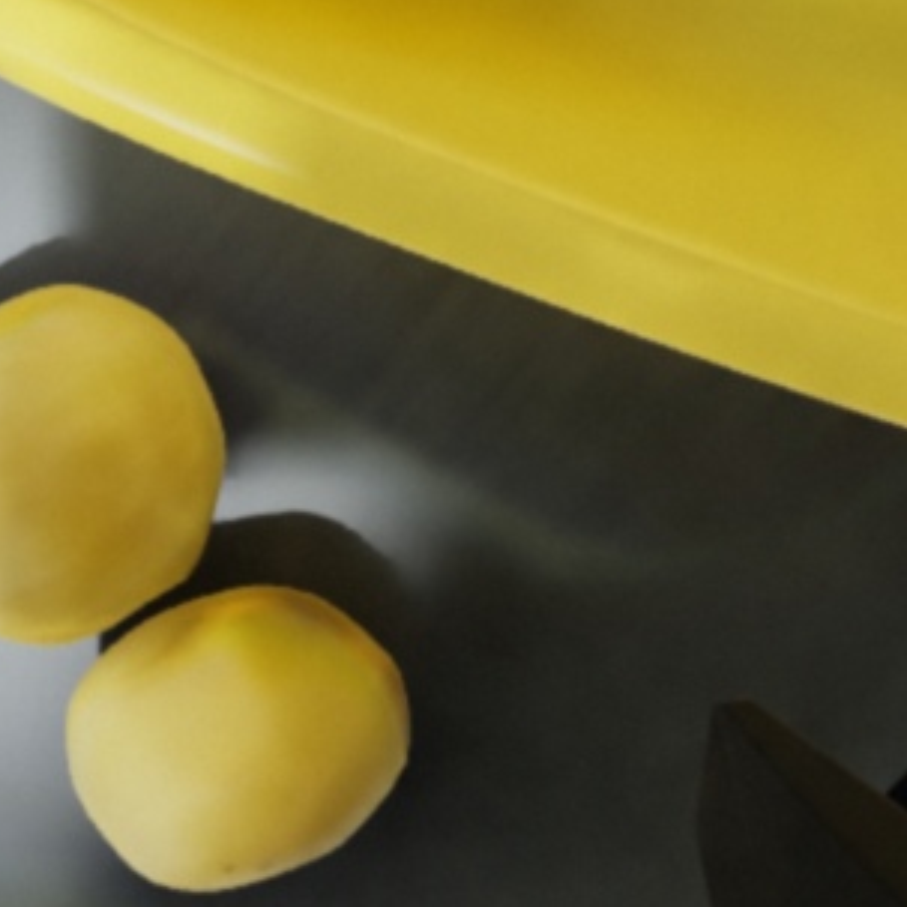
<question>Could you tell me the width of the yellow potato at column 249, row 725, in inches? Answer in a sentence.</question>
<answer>The span of the yellow potato at column 249, row 725 from edge to edge is 1.8 inches.</answer>
